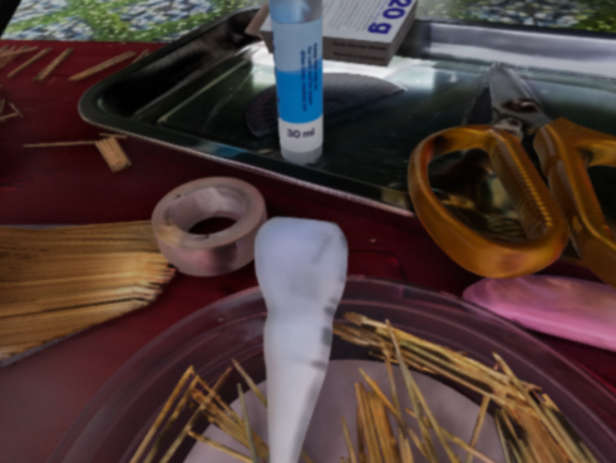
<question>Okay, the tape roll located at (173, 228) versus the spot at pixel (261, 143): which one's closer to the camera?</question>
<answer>the tape roll located at (173, 228)</answer>
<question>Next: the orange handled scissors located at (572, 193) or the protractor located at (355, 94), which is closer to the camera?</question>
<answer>the orange handled scissors</answer>
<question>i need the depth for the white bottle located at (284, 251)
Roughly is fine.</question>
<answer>approx. 0.14 metres</answer>
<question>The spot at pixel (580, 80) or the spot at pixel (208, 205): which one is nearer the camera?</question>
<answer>the spot at pixel (208, 205)</answer>
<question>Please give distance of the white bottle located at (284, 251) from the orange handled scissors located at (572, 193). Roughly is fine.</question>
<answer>approx. 0.10 metres</answer>
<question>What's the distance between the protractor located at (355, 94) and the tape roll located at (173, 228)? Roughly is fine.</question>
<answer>approx. 0.15 metres</answer>
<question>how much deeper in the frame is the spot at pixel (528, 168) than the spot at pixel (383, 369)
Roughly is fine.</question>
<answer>approx. 0.03 metres</answer>
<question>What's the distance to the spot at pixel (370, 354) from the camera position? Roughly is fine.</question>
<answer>approx. 0.14 metres</answer>
